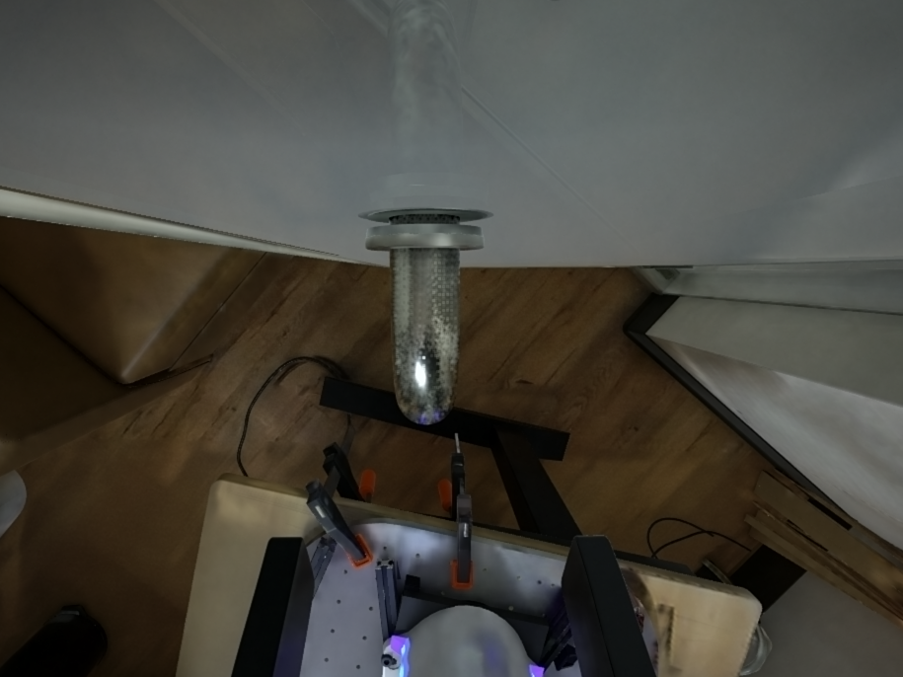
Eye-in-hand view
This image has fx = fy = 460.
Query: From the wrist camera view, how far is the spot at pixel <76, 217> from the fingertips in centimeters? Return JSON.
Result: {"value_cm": 11.1}
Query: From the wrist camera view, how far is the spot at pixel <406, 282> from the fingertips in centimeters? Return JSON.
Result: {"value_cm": 6.3}
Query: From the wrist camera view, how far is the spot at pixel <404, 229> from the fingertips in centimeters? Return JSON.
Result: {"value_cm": 7.5}
